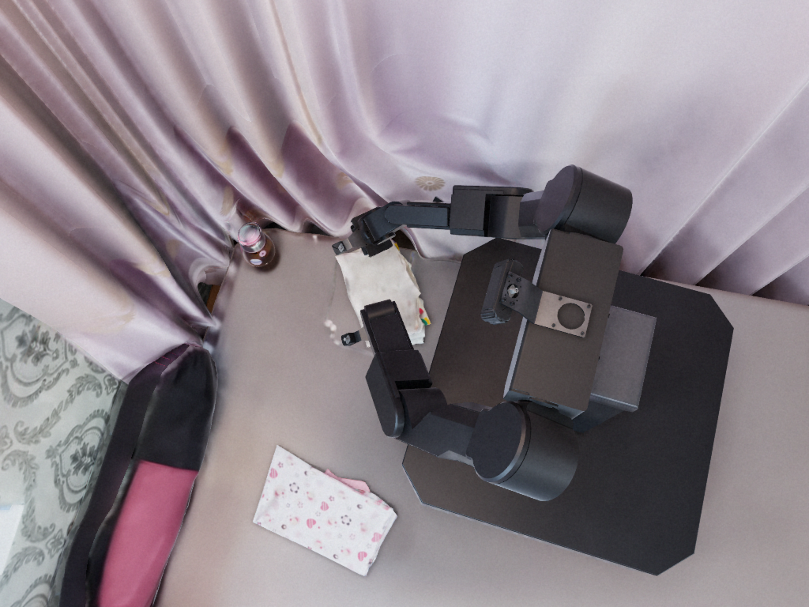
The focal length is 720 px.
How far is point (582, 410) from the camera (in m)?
1.015
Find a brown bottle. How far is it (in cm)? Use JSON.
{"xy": [266, 250], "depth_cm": 181.8}
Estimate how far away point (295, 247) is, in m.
1.893
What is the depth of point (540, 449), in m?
0.997
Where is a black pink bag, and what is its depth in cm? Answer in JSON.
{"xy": [100, 569], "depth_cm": 153.0}
